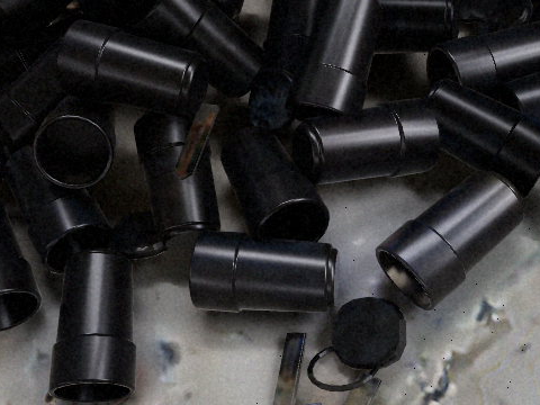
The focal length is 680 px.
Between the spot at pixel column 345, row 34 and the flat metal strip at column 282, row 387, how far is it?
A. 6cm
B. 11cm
B.
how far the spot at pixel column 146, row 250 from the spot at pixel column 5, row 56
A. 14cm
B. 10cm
B.
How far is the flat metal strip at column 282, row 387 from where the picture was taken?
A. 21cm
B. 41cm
A.
